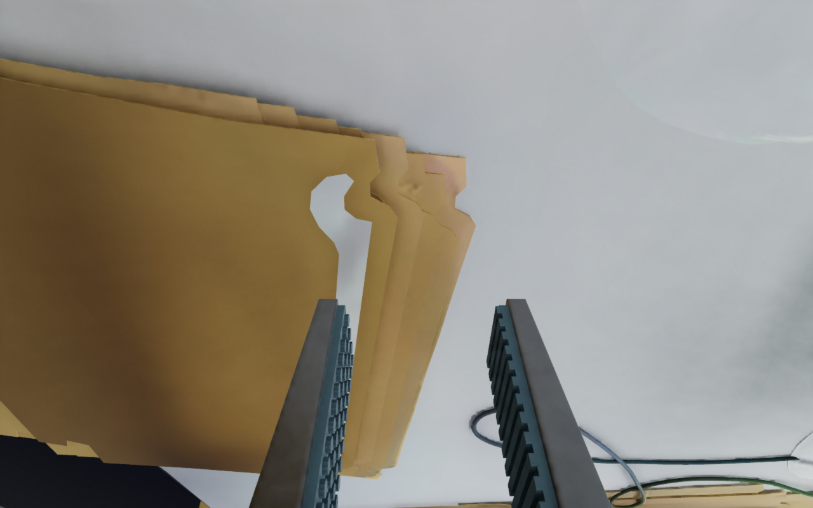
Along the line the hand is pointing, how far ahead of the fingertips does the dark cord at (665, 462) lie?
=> Looks like 82mm.
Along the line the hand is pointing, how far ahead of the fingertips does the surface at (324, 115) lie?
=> Looks like 65mm.
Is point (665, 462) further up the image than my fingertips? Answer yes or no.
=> No.
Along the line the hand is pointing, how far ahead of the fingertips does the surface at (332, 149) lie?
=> Looks like 58mm.
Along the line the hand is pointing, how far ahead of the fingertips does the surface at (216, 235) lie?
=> Looks like 63mm.
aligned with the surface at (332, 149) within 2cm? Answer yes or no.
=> no
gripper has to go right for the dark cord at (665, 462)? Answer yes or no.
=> yes
